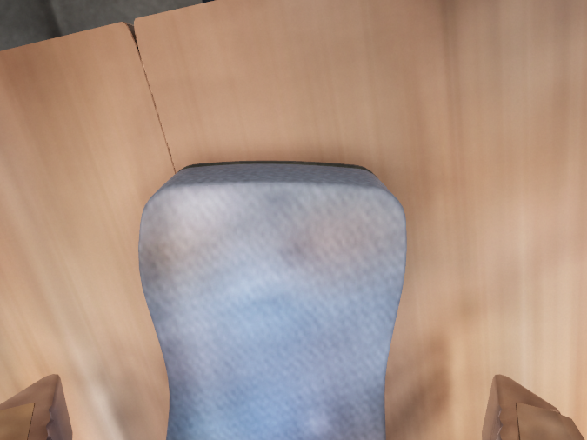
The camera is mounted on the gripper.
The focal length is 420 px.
**How far from the camera would you say the blue grey sponge seen at (272, 270) is (centimetres)?**
11.8 cm

**Checking: how far is the spot at (200, 358) from my camera right now (centimetres)?**
12.6 cm

**Determine whether the spot at (445, 430) is positioned at a distance of less than 29 cm from the camera. (Y/N)**
Y

**The blue grey sponge seen at (272, 270) is how far from the spot at (67, 117) (centimetres)?**
8.3 cm

**What distance is the spot at (63, 380) from the camera at (centimetres)?**
16.6 cm

**How far is the spot at (193, 246) from where the picture was taken (centimetres)?**
11.4 cm

